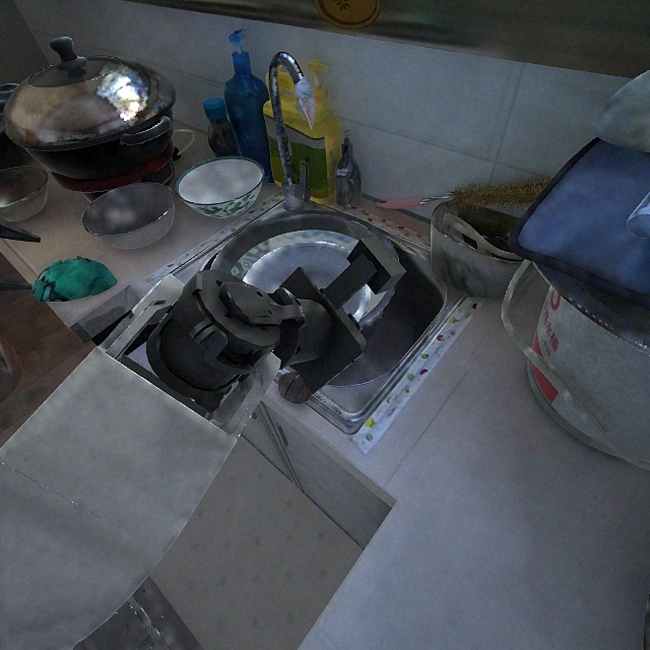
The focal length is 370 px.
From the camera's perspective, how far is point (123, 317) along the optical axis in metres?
0.731

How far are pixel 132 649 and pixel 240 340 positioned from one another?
3.242 feet

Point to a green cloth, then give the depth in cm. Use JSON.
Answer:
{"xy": [91, 272], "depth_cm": 70.9}

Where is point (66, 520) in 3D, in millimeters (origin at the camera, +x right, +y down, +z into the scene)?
(-117, 88, 167)

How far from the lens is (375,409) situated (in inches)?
19.76

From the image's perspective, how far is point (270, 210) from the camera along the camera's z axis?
2.670ft

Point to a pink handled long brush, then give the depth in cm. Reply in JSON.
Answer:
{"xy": [495, 197], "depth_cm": 56.6}

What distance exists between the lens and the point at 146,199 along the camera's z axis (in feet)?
2.689

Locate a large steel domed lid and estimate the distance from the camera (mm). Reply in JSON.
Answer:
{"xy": [99, 94], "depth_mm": 678}

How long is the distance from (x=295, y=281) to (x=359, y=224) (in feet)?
1.484

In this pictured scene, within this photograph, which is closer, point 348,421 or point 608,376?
point 608,376

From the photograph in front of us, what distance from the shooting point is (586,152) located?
33.0cm

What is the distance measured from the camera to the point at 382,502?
52.6 centimetres

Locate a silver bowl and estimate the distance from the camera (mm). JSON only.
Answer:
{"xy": [132, 226], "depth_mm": 810}

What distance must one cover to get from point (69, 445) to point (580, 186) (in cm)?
38.0

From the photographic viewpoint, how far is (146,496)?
0.182m

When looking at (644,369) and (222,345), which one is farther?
(644,369)

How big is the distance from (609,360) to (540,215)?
0.496 feet

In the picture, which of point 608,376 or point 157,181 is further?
point 157,181

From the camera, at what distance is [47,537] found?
164mm

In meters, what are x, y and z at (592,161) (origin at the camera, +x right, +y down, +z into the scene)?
(0.220, -0.134, 0.303)
